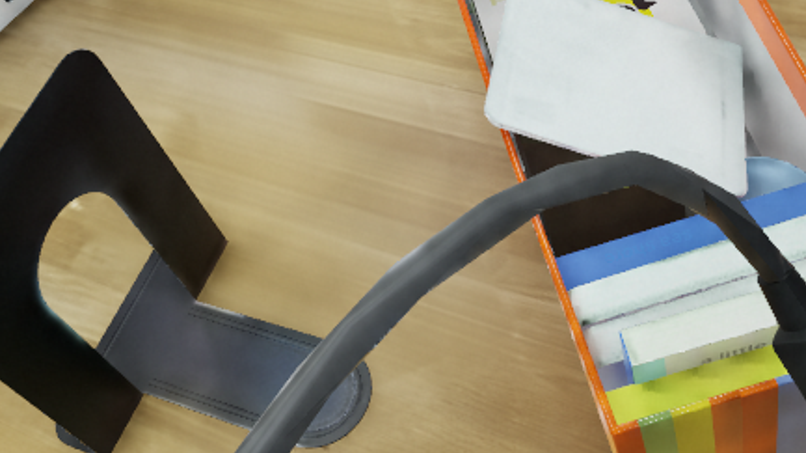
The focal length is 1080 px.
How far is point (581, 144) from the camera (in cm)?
38.8
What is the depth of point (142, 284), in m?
0.530
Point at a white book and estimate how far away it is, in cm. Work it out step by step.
Position in the image: (637, 75)
Edge pixels: (497, 47), (744, 123)
Span in the image = sqrt((744 - 497)^2 + (123 - 47)^2) = 258 px
Real span ≈ 10.0 cm
Distance = focal length * real span / span in the image = 1080 * 10.0 / 258 = 41.9 cm
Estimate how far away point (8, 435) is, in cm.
50.6
